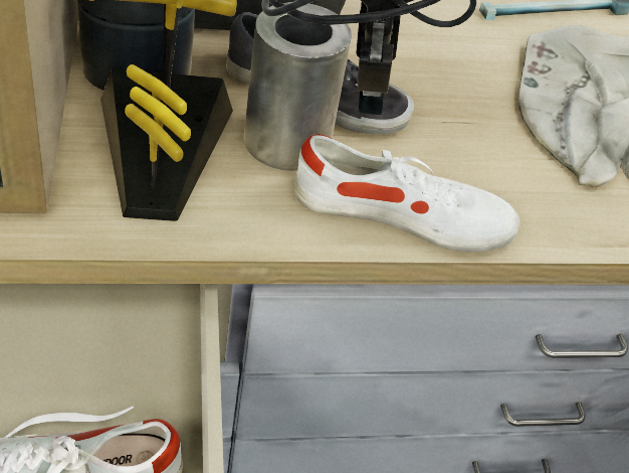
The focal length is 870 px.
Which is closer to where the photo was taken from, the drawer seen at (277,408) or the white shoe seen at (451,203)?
the white shoe
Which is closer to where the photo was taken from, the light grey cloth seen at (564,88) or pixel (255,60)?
pixel (255,60)
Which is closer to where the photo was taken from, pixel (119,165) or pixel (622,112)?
pixel (119,165)
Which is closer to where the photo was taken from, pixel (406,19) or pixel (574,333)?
pixel (574,333)
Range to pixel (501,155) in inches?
40.7in
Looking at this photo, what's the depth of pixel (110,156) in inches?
37.1in
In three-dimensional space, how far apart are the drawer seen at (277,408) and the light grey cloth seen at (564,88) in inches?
21.5in
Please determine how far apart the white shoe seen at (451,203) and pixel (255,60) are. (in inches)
9.9in
